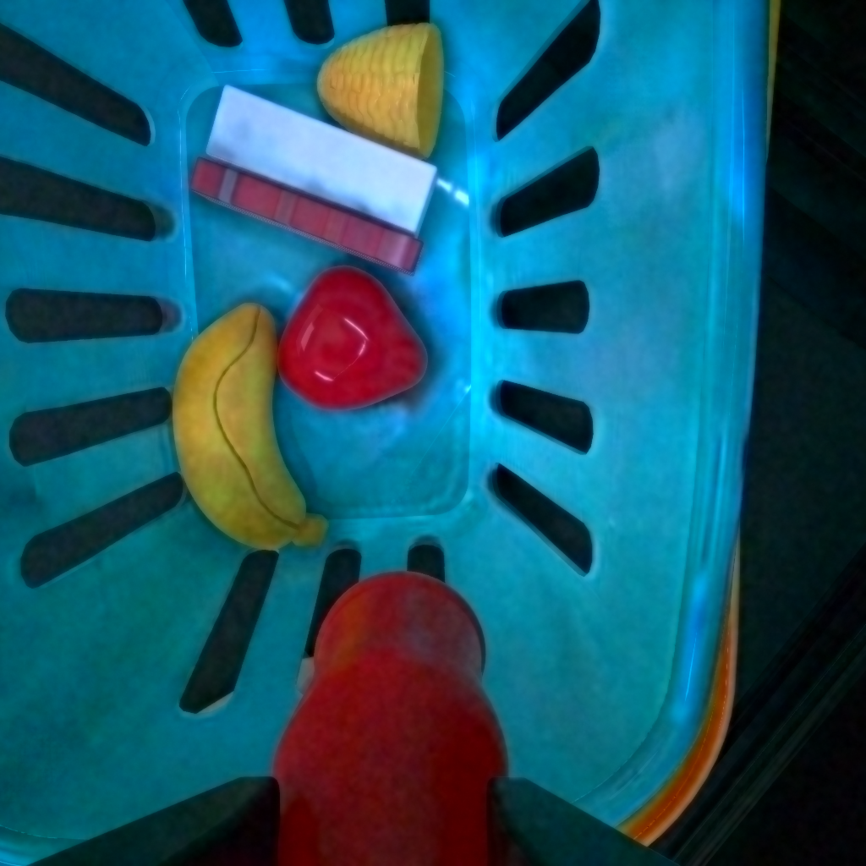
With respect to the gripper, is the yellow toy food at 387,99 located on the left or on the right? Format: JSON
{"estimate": "left"}
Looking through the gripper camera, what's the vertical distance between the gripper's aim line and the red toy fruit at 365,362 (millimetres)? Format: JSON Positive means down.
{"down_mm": -55}
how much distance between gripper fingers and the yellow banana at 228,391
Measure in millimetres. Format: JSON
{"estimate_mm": 166}
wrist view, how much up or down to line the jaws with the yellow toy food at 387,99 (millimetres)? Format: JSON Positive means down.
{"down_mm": -133}
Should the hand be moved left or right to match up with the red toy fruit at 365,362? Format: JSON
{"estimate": "left"}
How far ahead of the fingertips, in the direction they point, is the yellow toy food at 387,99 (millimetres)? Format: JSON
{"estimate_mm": 134}
